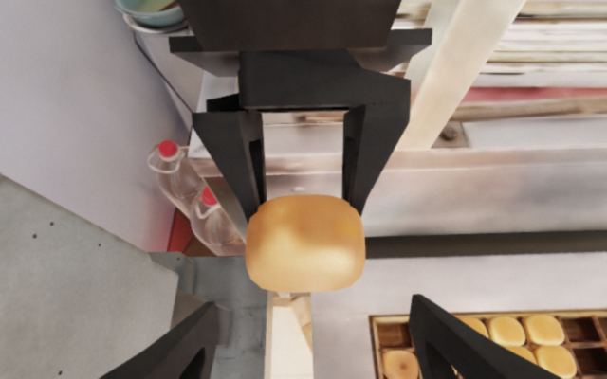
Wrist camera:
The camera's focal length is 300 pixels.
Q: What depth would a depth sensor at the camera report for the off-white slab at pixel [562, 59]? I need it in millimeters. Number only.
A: 264
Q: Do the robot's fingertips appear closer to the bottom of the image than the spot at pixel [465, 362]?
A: No.
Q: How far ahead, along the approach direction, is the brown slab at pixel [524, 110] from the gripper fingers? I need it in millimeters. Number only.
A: 241
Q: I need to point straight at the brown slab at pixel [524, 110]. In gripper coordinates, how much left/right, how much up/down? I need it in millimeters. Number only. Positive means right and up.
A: (230, 43)
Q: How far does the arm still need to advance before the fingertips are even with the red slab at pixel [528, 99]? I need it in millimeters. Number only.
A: 243
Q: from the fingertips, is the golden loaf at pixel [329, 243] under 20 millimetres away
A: No.
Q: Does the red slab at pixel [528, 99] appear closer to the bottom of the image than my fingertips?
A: No.
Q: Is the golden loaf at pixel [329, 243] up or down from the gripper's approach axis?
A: up
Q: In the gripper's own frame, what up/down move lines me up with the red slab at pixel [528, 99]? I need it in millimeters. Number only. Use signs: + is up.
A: 53
